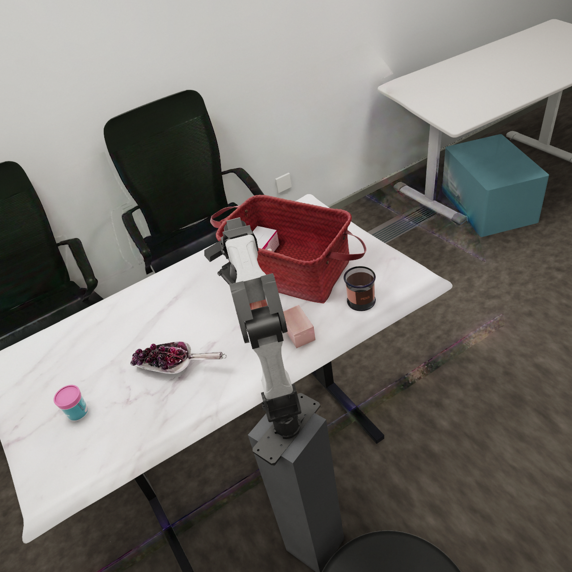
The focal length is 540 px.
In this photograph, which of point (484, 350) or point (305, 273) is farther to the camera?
point (484, 350)

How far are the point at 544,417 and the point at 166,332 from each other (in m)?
1.447

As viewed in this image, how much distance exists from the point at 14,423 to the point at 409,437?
1.364 m

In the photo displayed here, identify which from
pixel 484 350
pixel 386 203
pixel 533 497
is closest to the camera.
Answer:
pixel 533 497

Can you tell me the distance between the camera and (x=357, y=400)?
2223 mm

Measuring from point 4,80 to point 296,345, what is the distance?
1429mm

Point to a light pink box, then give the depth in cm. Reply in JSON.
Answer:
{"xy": [304, 336], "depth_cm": 150.8}

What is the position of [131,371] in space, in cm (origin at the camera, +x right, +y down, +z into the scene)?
(-44.0, 24.3, 154.6)

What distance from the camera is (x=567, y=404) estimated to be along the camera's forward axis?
2.083 metres

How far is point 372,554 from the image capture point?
5.180 feet

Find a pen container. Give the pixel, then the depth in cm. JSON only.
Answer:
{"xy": [362, 290], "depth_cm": 154.0}

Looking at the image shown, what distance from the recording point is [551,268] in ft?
8.612

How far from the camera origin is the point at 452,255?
9.145 feet

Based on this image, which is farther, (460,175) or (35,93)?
(460,175)

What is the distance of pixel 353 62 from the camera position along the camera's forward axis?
2727 millimetres

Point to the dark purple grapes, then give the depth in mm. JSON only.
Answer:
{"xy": [141, 355], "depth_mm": 1511}

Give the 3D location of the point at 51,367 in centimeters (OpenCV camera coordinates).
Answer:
(-69.0, 24.0, 159.9)

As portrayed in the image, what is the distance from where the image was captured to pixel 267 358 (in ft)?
3.739

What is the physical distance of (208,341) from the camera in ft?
5.221

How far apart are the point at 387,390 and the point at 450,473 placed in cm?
41.7
